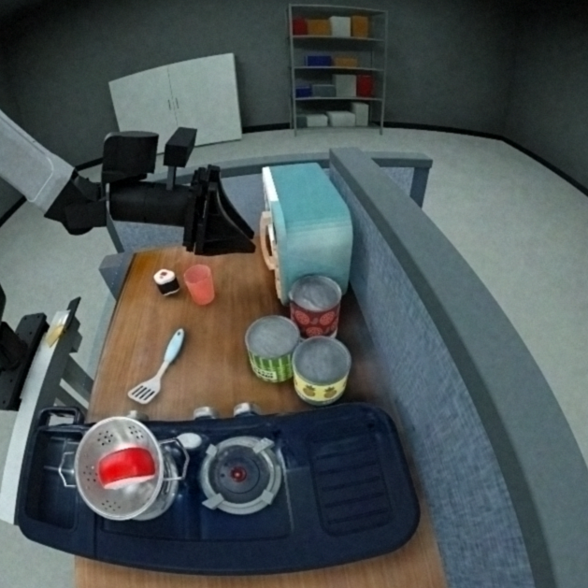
From the viewpoint of this photo, the silver metal colander @ 149,489 is 8.3 in away.
The camera sees pixel 78,494 at a depth of 8.0 in.
Pixel 281,483 appears at a camera distance of 9.3 in.
The distance between the lens and pixel 293,232 is 13.6 in.
The camera sees pixel 222,580 at a depth of 7.5 in.
Looking through the camera, pixel 272,488 is about 9.0 in away.
